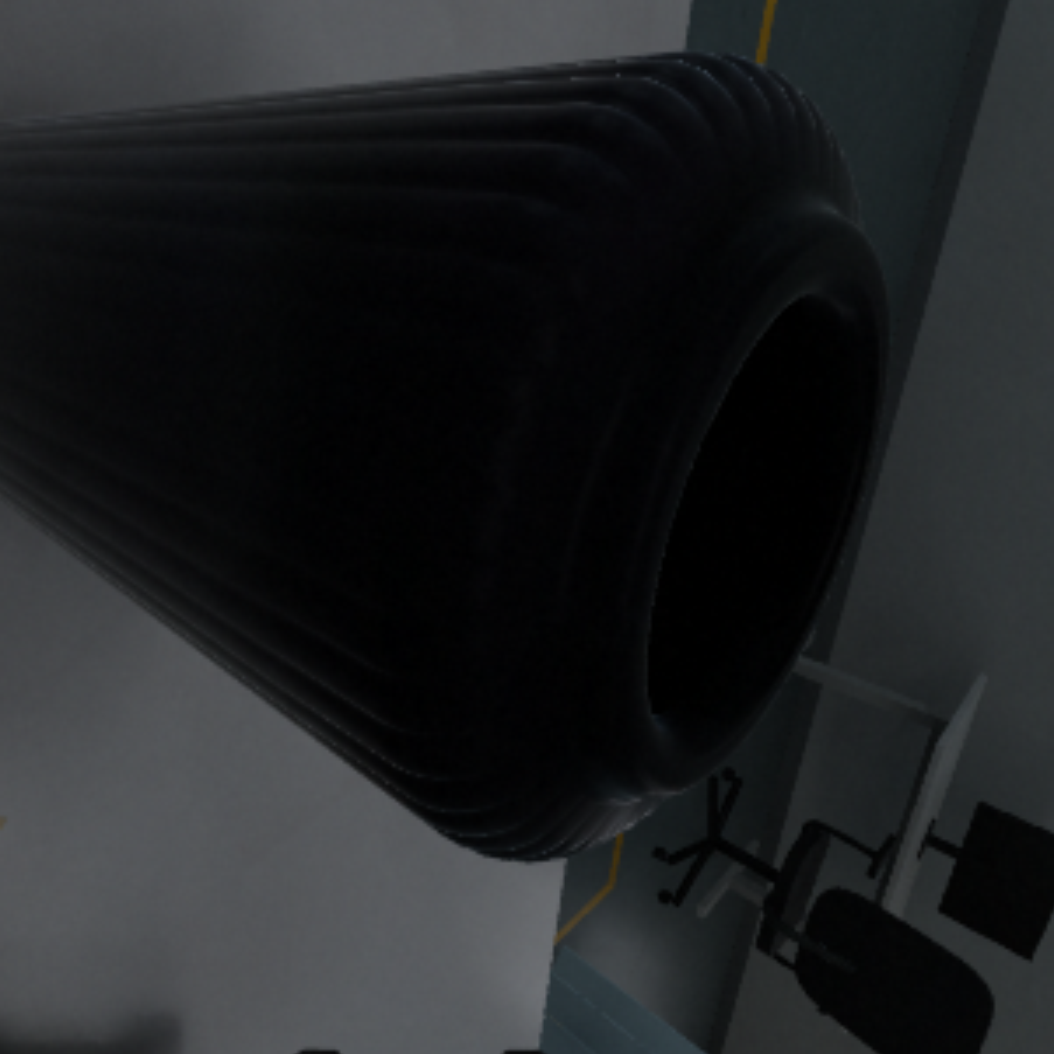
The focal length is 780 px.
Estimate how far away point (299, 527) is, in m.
0.069
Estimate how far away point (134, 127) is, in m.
0.116
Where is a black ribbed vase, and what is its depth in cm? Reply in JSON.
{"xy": [236, 358], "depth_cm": 7.5}
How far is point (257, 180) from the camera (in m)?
0.084
